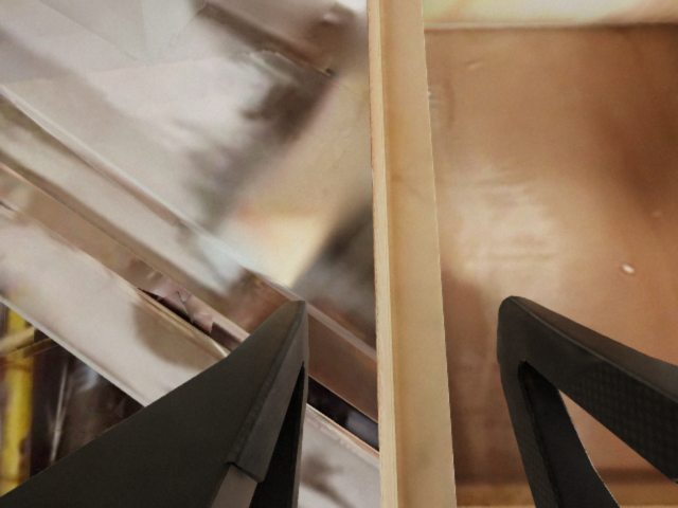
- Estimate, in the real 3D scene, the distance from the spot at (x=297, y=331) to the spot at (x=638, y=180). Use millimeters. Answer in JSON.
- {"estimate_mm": 149}
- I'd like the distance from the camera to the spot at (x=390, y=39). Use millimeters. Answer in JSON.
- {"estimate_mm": 126}
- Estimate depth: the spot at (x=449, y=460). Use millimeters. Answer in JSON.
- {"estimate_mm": 97}
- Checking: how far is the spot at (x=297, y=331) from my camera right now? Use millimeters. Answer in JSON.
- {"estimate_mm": 76}
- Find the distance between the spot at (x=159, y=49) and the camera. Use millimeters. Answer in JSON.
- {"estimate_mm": 170}
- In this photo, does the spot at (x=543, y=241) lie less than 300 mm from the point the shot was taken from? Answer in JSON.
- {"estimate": true}
